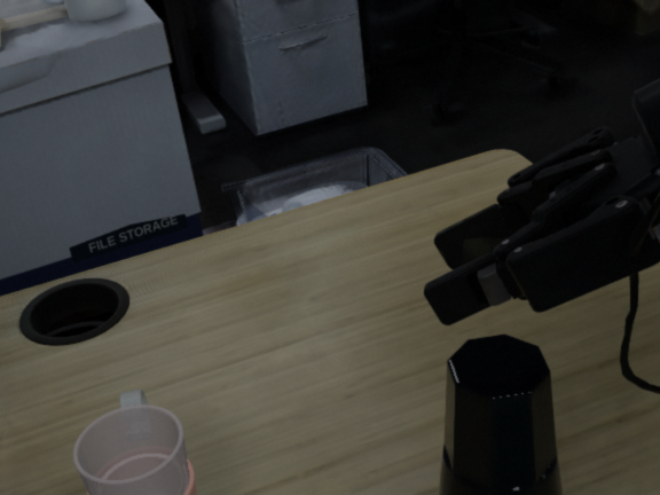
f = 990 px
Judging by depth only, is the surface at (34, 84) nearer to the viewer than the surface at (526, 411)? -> no
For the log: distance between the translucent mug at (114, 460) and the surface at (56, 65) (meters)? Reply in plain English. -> Taking depth into account, the translucent mug at (114, 460) and the surface at (56, 65) are 0.586 m apart.
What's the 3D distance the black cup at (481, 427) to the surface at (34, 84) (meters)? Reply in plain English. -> Taking depth into account, the black cup at (481, 427) and the surface at (34, 84) are 0.709 m apart.
